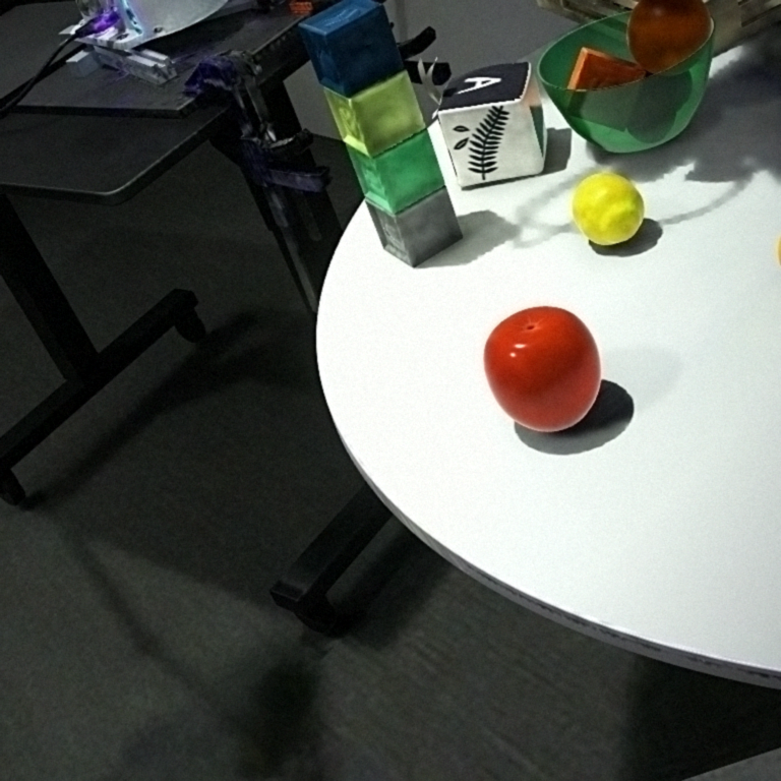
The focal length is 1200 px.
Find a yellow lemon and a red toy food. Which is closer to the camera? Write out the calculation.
Yellow lemon: pixel (602, 195), depth ≈ 92.4 cm
Red toy food: pixel (545, 391), depth ≈ 76.3 cm
Comparison: 76.3 < 92.4
Closer to the camera: red toy food
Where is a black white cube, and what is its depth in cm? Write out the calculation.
Pixel: (507, 97)
Opposite edges: (476, 69), (497, 180)
Apparent size = √((497 − 476)² + (180 − 69)²) = 113 px
Physical size ≈ 10.5 cm
Distance from the camera = focal length × physical size ÷ apparent size = 1200 × 10.5 ÷ 113 = 111.5 cm
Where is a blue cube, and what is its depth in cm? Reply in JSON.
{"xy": [365, 38], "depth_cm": 92.4}
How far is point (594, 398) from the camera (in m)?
0.79
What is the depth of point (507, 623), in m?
1.68
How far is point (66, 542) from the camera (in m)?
2.18
